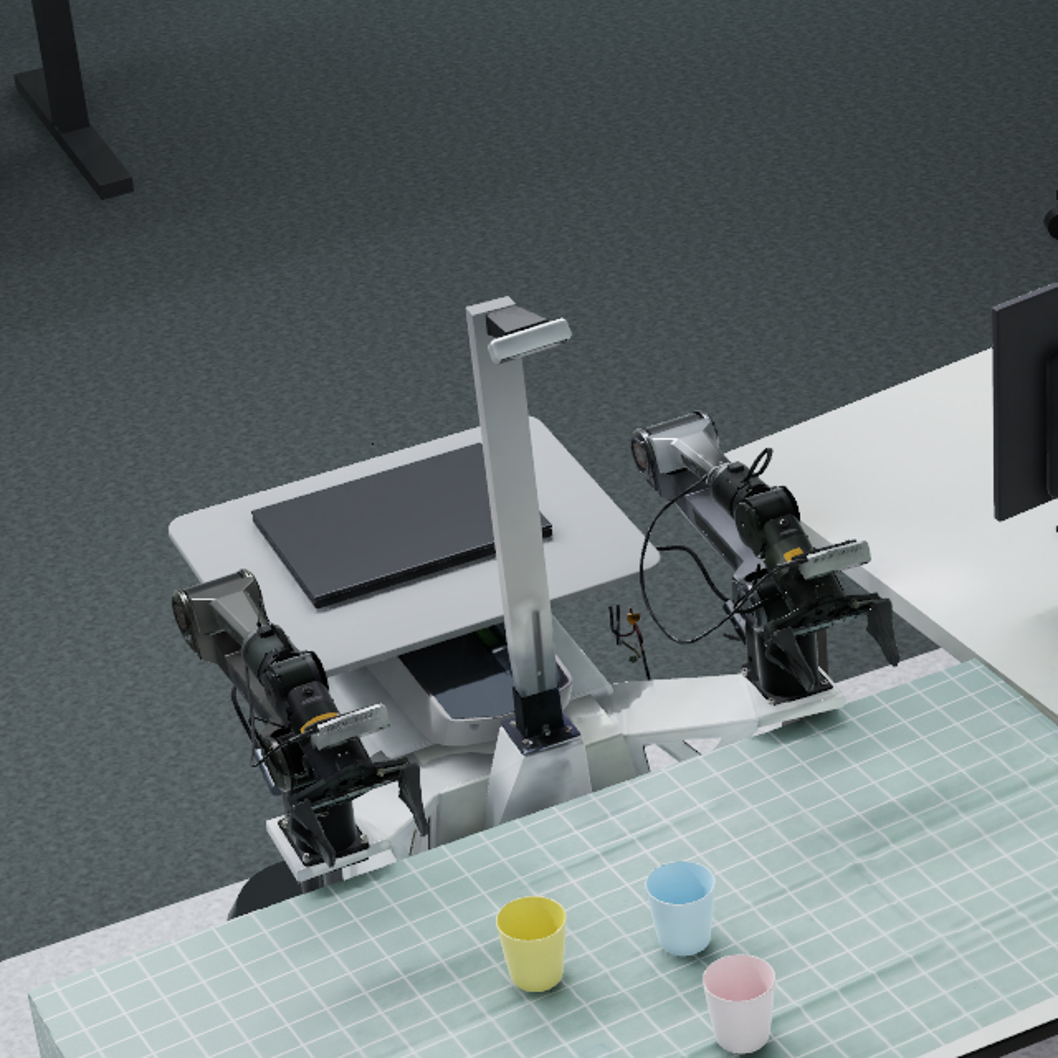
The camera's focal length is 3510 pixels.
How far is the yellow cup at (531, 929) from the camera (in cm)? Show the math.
Physical span ≈ 10.2 cm
Edges: (531, 895), (531, 991)
Span in the image = 991 - 895 = 96 px
Depth = focal length × physical span / span in the image = 3510 × 10.2 / 96 = 372.9 cm
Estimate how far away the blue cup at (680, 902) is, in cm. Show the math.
Physical span ≈ 10.1 cm
Edges: (680, 861), (680, 955)
Span in the image = 955 - 861 = 94 px
Depth = focal length × physical span / span in the image = 3510 × 10.1 / 94 = 377.1 cm
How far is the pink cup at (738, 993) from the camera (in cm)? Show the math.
Physical span ≈ 10.3 cm
Edges: (738, 954), (738, 1053)
Span in the image = 1053 - 954 = 99 px
Depth = focal length × physical span / span in the image = 3510 × 10.3 / 99 = 365.2 cm
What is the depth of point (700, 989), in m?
3.770
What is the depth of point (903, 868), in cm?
391.0
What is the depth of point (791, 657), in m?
3.949
